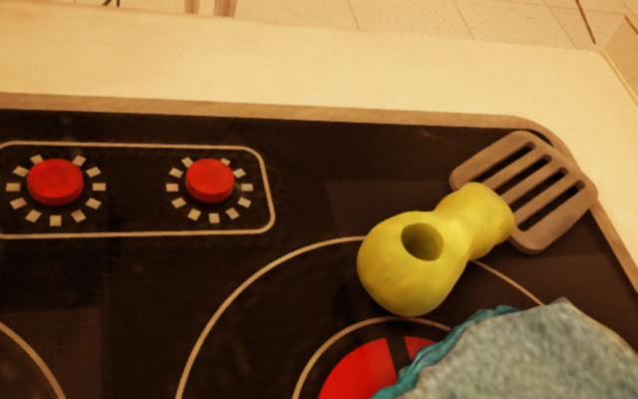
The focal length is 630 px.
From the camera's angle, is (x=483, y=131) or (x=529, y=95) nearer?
(x=483, y=131)

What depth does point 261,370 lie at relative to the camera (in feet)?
0.443

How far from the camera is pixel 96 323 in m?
0.132

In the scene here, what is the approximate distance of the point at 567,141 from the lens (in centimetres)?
22.1

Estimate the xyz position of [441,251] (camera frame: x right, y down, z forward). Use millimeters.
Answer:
(27, 12, 141)

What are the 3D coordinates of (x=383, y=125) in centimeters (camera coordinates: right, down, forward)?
(2.0, -2.3, 19.5)

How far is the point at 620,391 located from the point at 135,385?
0.352 ft

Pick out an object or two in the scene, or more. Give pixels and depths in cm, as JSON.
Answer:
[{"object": "slotted spatula", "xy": [435, 250], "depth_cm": 14.4}]

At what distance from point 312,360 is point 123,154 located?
72 mm

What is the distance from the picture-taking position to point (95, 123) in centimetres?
16.7

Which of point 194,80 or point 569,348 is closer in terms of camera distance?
point 569,348

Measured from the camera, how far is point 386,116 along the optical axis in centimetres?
19.8

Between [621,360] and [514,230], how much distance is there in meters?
0.044

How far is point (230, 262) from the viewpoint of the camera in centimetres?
15.0

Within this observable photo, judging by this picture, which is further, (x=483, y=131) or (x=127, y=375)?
(x=483, y=131)

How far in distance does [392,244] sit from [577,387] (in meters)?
0.053

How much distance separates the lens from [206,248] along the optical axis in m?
0.151

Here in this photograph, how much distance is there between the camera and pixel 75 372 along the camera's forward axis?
0.125 m
